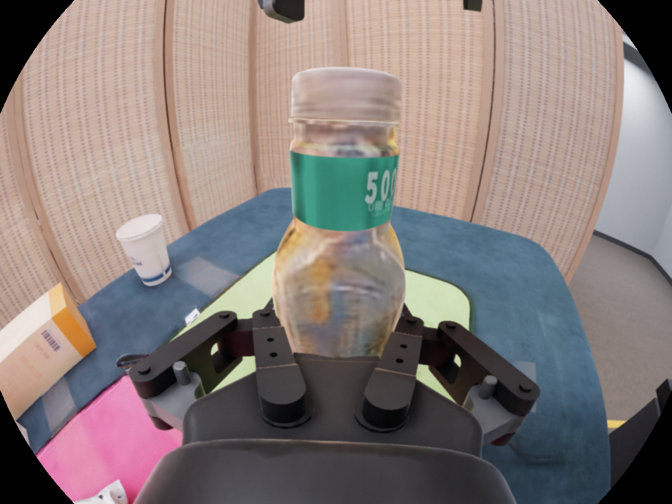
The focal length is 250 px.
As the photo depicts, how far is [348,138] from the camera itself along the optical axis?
72 mm

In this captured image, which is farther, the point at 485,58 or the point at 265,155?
the point at 265,155

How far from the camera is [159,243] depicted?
28.8cm

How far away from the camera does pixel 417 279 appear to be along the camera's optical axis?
324mm

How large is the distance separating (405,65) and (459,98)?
8.31 inches

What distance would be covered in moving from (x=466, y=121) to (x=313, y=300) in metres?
0.772

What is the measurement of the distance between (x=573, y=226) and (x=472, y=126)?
501 mm

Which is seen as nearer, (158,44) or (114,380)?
(114,380)

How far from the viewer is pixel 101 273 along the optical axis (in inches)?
22.06

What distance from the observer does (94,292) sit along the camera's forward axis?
1.806 feet

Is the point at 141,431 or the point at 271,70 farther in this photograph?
the point at 271,70

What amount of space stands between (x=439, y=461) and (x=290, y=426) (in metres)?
0.041

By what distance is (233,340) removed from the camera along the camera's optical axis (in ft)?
0.331

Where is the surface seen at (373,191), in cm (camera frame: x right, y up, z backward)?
(1.2, 2.0, -8.1)

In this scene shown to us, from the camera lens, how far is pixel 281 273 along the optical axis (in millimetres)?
97

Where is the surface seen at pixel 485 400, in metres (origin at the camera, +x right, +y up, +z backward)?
(0.050, -0.050, -0.063)

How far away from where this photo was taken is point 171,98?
0.544m
